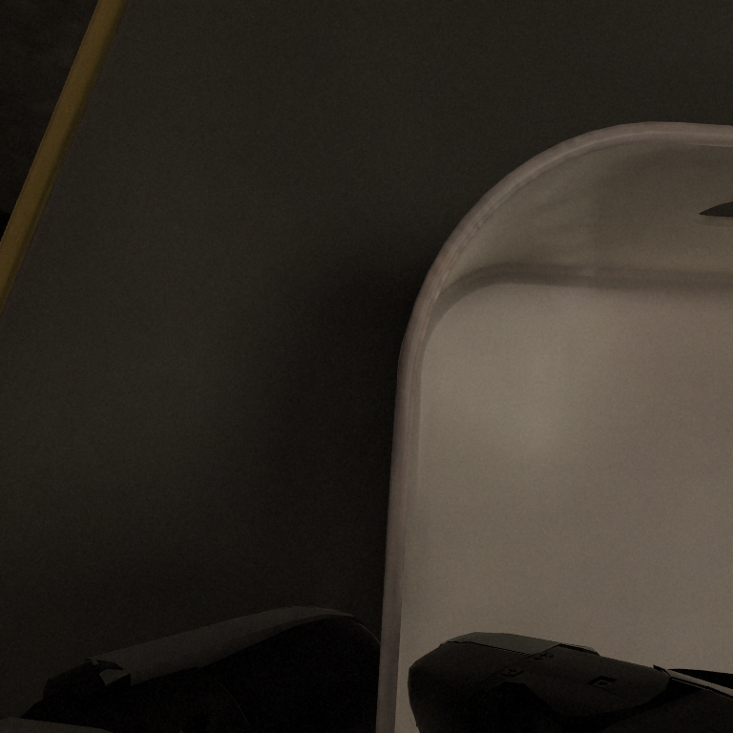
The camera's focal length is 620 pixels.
1. Looking at this photo, is the point at (93, 355) or the point at (557, 655) farther from where the picture was taken?
1) the point at (557, 655) 2) the point at (93, 355)
2)
2. Next, the distance between the point at (199, 6) and the point at (576, 226).
1) 10.7 in 2) 4.9 in 3) 2.3 in
2)
3. I'd like the distance from the camera to the point at (346, 185).
1) 12.3 in 2) 7.3 in
2)
4. Please report the distance between the lens and the point at (616, 595).
1) 7.6 in 2) 3.7 in 3) 1.8 in
1)
